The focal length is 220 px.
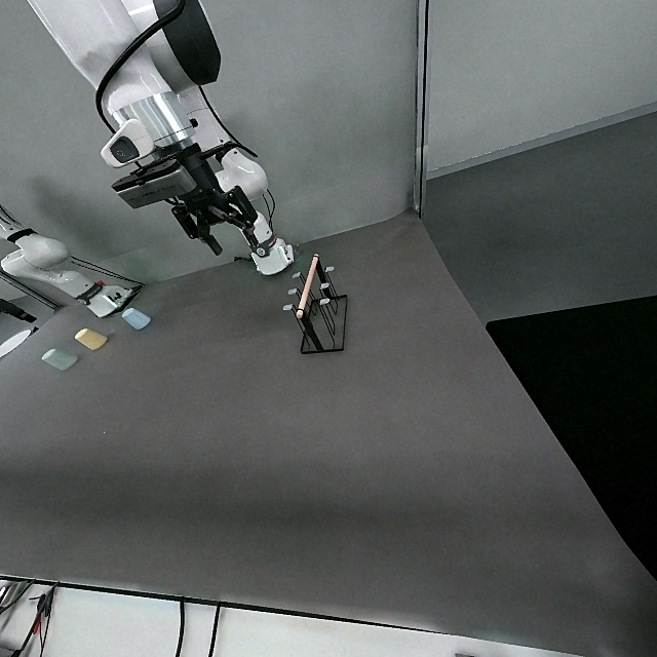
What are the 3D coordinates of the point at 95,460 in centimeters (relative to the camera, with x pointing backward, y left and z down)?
(-62.1, 66.9, 38.0)

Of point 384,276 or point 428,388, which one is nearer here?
point 428,388

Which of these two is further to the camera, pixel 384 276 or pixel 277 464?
pixel 384 276

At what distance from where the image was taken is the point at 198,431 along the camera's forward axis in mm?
588

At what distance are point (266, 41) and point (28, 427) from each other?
1.56 m

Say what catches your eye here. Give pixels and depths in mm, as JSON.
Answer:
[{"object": "black cup holder", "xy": [326, 292], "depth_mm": 751}, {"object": "green cup", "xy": [58, 361], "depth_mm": 958}]

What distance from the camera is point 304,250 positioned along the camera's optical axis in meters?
1.07

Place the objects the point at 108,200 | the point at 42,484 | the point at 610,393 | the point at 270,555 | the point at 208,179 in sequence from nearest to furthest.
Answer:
the point at 208,179 → the point at 270,555 → the point at 610,393 → the point at 42,484 → the point at 108,200

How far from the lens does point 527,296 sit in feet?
4.63

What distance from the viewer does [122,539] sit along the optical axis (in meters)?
0.47

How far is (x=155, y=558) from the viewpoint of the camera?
43.0 cm

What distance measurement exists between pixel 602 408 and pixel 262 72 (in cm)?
130.5

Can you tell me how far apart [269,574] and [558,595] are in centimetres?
41.7

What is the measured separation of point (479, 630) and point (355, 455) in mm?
253

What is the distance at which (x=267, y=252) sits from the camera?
2.979ft

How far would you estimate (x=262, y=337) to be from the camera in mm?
757

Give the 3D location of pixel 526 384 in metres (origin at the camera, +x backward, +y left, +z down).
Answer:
(-0.519, -0.475, 0.135)

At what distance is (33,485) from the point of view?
62.7 cm
